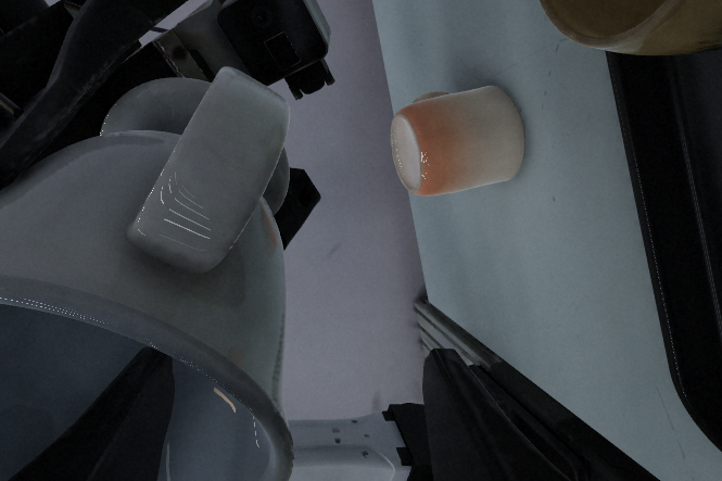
In camera coordinates, the cream orange cup has a depth of 14.6 in.
To reach the cream orange cup, the hand has to go right.
The horizontal and vertical correction to target pixel column 64, row 329 is 2.7 in left and 0.0 in up.
Pixel column 64, row 329 sits 5.2 in from the camera.
